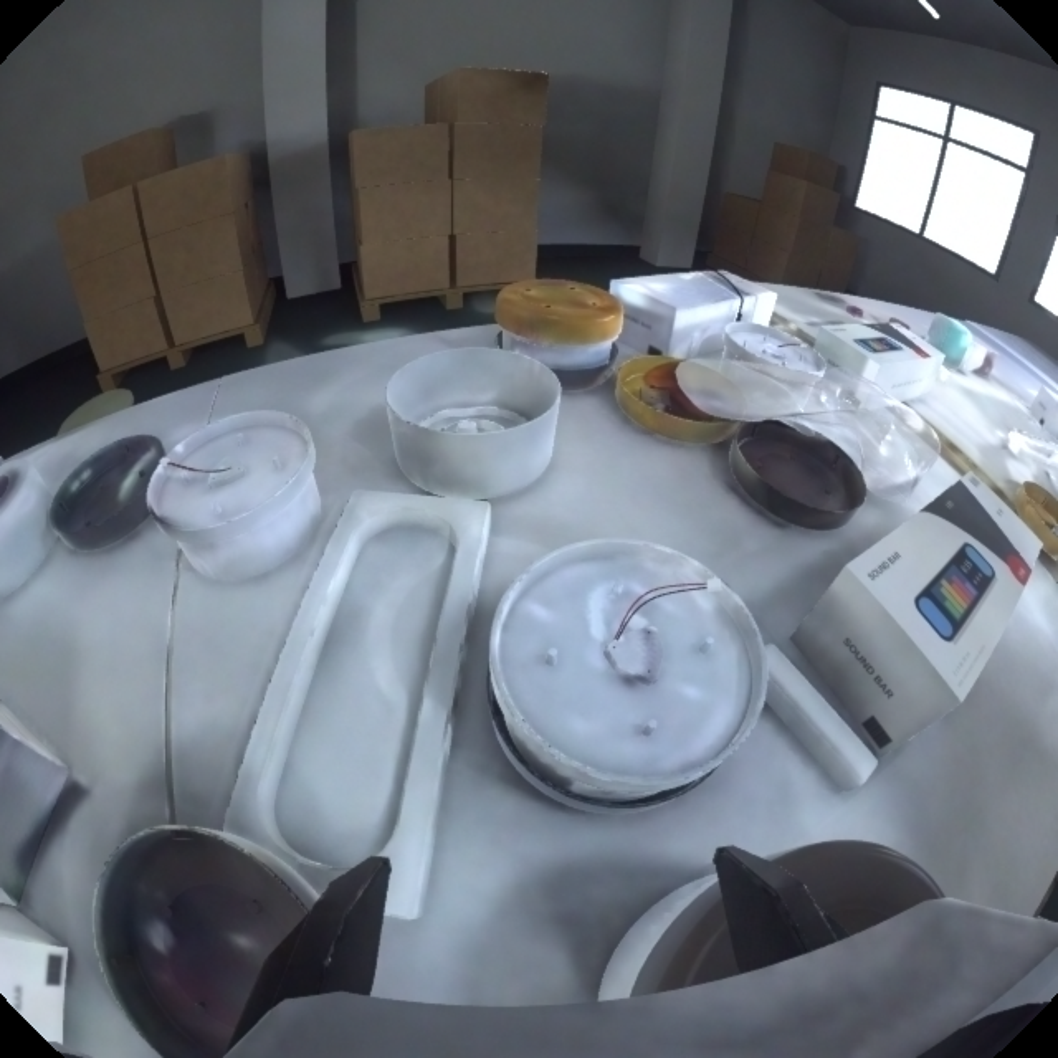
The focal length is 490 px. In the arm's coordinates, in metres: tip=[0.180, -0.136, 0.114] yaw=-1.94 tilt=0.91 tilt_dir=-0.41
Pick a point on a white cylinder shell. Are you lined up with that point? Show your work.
White cylinder shell: pixel (625, 954)
Going straight down, the gripper lands at: (524, 887)
Error right in the image ≈ 0.050 m
Error up in the image ≈ -0.043 m
Image right, in the arm's axes = (cos(yaw), sin(yaw)) = (cos(-1.94), sin(-1.94)) = (-0.361, -0.933)
Image up, in the arm's axes = (-sin(yaw), cos(yaw)) = (0.933, -0.361)
Move = error right × image right + error up × image up = 0.050 × (-0.361, -0.933) + (-0.043) × (0.933, -0.361) = (-0.058, -0.031) m
Target = tip + move = (0.180, -0.136) + (-0.058, -0.031) = (0.122, -0.167) m
Distance to move = √((-0.058)² + (-0.031)²) = 0.066 m
Lined up (within 0.02 m)? 0.066 ≥ 0.02, so no
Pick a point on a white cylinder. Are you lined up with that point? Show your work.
White cylinder: pixel (609, 711)
Going straight down, the gripper lands at: (524, 887)
Error right in the image ≈ 0.044 m
Error up in the image ≈ 0.095 m
Image right, in the arm's axes = (cos(yaw), sin(yaw)) = (cos(-1.94), sin(-1.94)) = (-0.361, -0.933)
Image up, in the arm's axes = (-sin(yaw), cos(yaw)) = (0.933, -0.361)
Move = error right × image right + error up × image up = 0.044 × (-0.361, -0.933) + 0.095 × (0.933, -0.361) = (0.073, -0.075) m
Target = tip + move = (0.180, -0.136) + (0.073, -0.075) = (0.253, -0.211) m
Distance to move = √(0.073² + (-0.075)²) = 0.105 m
Lined up (within 0.02 m)? 0.105 ≥ 0.02, so no
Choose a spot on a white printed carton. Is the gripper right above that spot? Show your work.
White printed carton: pixel (921, 657)
Going straight down, the gripper lands at: (524, 887)
Error right in the image ≈ 0.266 m
Error up in the image ≈ 0.099 m
Image right, in the arm's axes = (cos(yaw), sin(yaw)) = (cos(-1.94), sin(-1.94)) = (-0.361, -0.933)
Image up, in the arm's axes = (-sin(yaw), cos(yaw)) = (0.933, -0.361)
Move = error right × image right + error up × image up = 0.266 × (-0.361, -0.933) + 0.099 × (0.933, -0.361) = (-0.004, -0.284) m
Target = tip + move = (0.180, -0.136) + (-0.004, -0.284) = (0.176, -0.420) m
Distance to move = √((-0.004)² + (-0.284)²) = 0.284 m
Lined up (within 0.02 m)? 0.284 ≥ 0.02, so no
